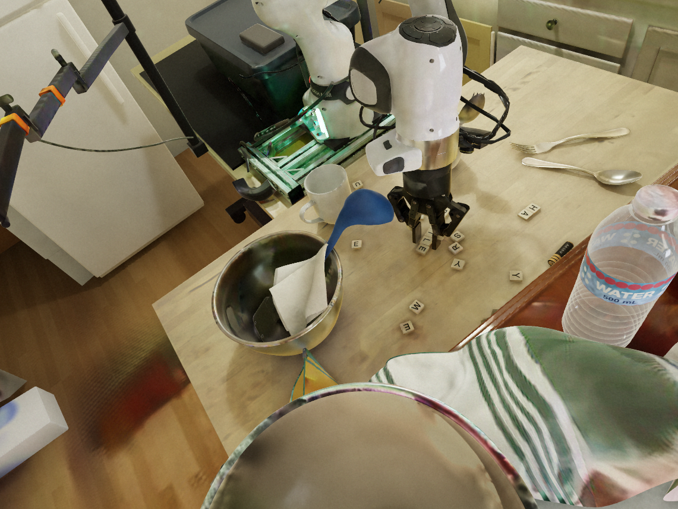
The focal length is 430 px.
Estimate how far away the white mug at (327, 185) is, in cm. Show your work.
Actual span ≈ 11.2 cm
Endpoints: (322, 221), (331, 164)
Span in pixels = √((331 - 322)² + (221 - 164)²) = 58 px
Depth = focal length × actual span / span in pixels = 430 × 11.2 / 58 = 83.0 cm
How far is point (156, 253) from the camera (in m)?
2.370
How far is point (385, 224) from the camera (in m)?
0.834
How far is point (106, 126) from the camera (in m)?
1.894
